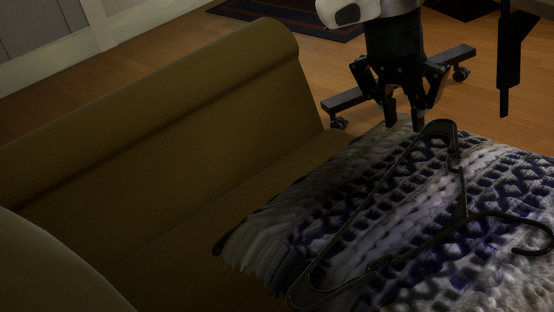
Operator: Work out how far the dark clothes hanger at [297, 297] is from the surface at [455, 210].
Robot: 228 mm
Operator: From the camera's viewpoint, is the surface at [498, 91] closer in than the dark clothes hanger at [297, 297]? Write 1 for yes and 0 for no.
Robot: 0
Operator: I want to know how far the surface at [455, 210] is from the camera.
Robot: 726 mm
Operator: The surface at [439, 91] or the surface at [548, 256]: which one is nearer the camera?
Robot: the surface at [548, 256]
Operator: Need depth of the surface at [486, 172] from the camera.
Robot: 787 mm
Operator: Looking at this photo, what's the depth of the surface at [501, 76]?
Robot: 1017 mm
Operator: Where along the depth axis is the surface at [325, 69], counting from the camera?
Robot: 2566 mm
